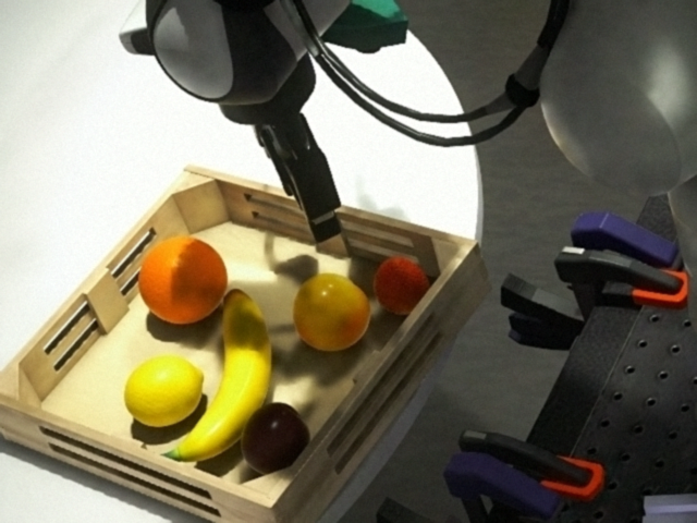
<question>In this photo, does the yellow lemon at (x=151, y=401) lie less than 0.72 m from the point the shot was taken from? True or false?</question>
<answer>False</answer>
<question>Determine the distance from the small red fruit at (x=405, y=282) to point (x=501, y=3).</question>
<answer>Roughly 1.64 m.</answer>
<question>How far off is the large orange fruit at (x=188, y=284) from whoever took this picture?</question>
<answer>1.55 m.</answer>
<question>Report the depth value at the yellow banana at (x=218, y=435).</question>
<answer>Close to 1.44 m.</answer>
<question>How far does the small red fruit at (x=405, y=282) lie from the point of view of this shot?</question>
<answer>Around 1.50 m.</answer>
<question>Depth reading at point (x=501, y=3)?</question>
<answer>The depth is 3.07 m.</answer>
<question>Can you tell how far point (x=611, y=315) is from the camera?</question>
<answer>Roughly 1.45 m.</answer>
